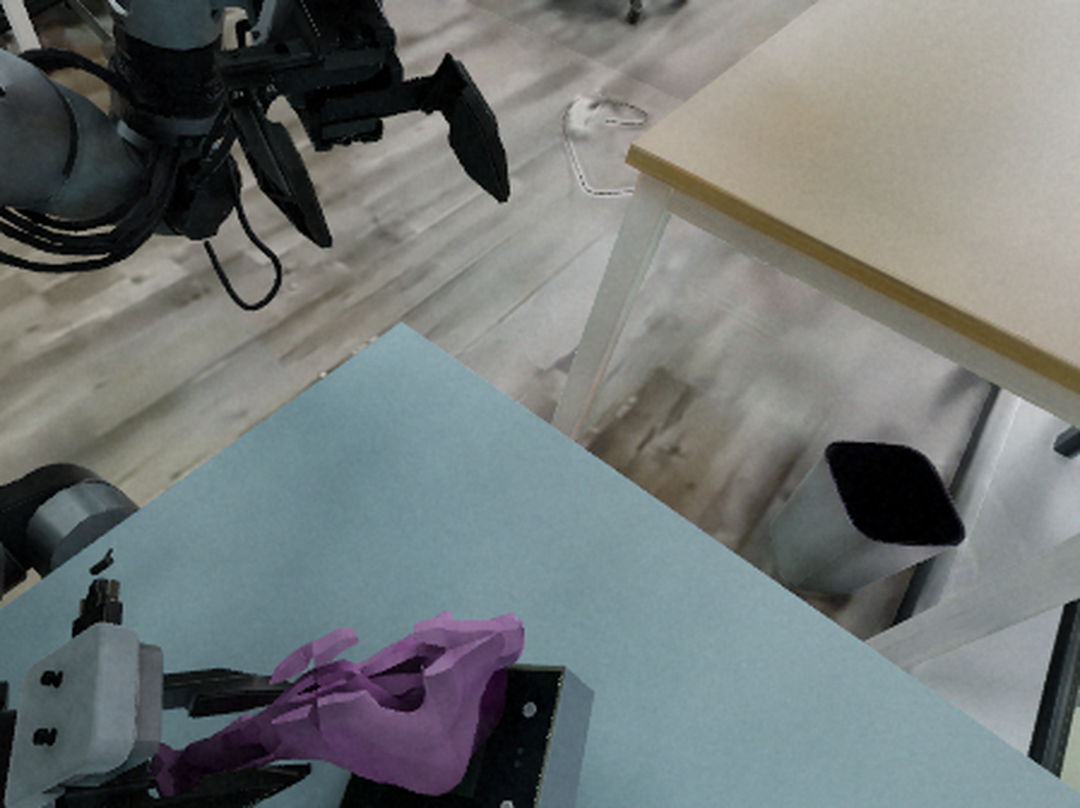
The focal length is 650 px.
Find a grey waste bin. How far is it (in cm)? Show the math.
Pixel: (886, 511)
Edges: (827, 445), (885, 576)
Size in pixels = √((885 - 827)² + (576 - 445)²) = 143 px
True size ≈ 27.3 cm
Distance = focal length · true size / size in pixels = 650 · 27.3 / 143 = 124.1 cm
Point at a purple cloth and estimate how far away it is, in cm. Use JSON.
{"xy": [412, 700], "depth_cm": 29.3}
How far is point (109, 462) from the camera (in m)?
1.35
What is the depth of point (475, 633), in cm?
29.0
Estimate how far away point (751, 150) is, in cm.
85.1
